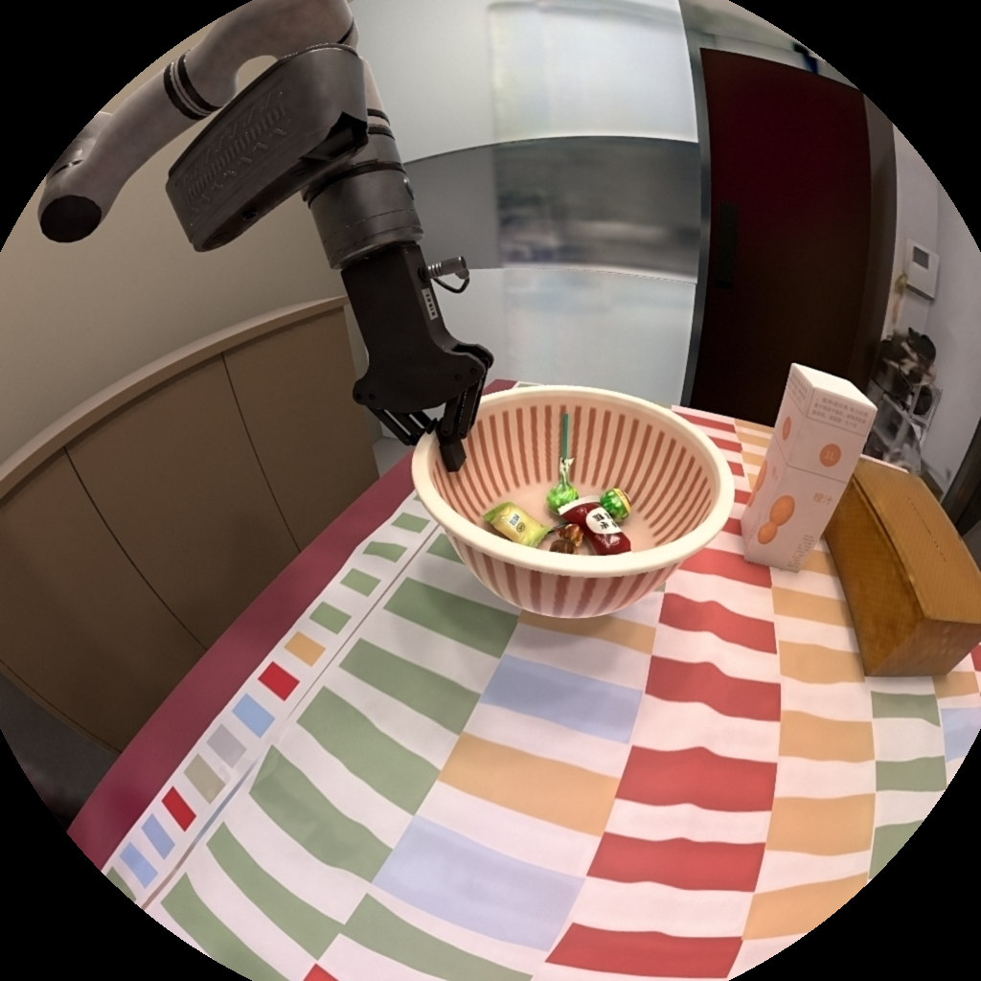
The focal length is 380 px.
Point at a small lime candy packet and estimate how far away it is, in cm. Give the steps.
Position in the image: (532, 529)
Endpoints: (492, 508), (541, 540)
Span in pixels = √((541 - 492)² + (540 - 508)²) = 59 px
True span ≈ 4.4 cm
Distance = focal length · true span / span in pixels = 380 · 4.4 / 59 = 28.3 cm
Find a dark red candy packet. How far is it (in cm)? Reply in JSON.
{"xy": [584, 515], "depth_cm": 25.7}
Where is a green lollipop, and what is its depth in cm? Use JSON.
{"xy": [555, 500], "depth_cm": 27.5}
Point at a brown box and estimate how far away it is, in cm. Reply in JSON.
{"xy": [865, 559], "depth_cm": 23.1}
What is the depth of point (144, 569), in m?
0.676
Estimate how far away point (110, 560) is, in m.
0.579
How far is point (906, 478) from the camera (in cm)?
25.1
